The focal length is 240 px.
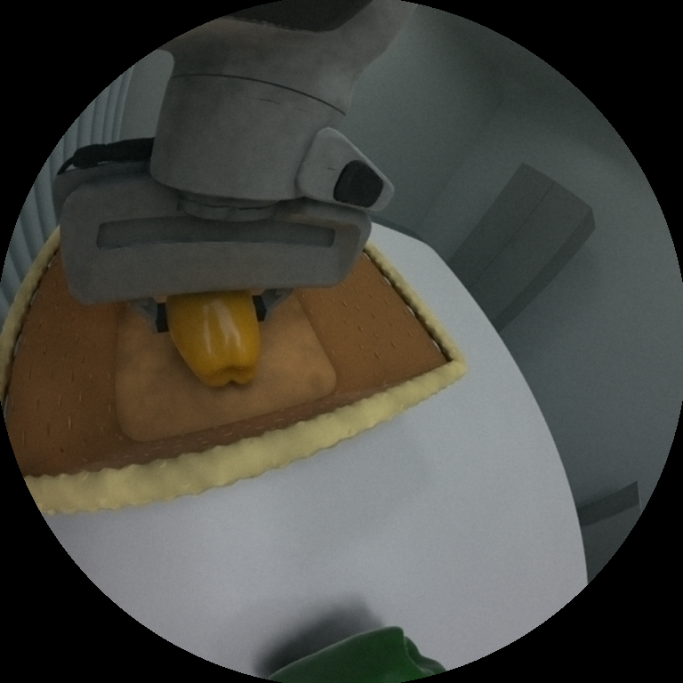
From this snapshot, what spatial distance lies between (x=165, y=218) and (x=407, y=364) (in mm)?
204

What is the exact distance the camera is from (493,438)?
280 millimetres

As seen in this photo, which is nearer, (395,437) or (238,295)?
(238,295)

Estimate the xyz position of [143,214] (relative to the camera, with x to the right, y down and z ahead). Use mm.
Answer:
(-92, -59, 73)

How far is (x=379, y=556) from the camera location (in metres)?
0.138

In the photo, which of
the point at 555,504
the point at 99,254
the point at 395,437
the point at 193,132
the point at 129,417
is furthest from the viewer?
the point at 555,504

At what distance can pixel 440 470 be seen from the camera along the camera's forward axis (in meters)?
0.216

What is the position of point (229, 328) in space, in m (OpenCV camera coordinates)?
(-0.072, -0.008, 0.142)

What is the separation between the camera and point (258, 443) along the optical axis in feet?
0.269

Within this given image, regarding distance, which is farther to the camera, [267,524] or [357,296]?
[357,296]

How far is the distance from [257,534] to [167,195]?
0.682 ft

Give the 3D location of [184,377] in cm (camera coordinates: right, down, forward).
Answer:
(-13.0, 3.0, 16.6)

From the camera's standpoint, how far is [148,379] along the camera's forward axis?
149 millimetres

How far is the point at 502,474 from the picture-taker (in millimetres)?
243

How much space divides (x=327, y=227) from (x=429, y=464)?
0.237 meters

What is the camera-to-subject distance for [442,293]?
1.643ft

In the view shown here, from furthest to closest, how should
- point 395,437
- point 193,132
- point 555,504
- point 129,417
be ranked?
point 555,504, point 395,437, point 129,417, point 193,132

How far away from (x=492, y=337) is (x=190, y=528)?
62.0 centimetres

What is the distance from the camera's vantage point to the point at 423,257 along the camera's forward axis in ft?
2.005

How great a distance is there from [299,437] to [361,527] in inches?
5.17

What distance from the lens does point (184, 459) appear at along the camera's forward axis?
66 millimetres

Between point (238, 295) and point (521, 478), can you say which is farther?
point (521, 478)

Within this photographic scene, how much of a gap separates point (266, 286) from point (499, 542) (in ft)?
1.236
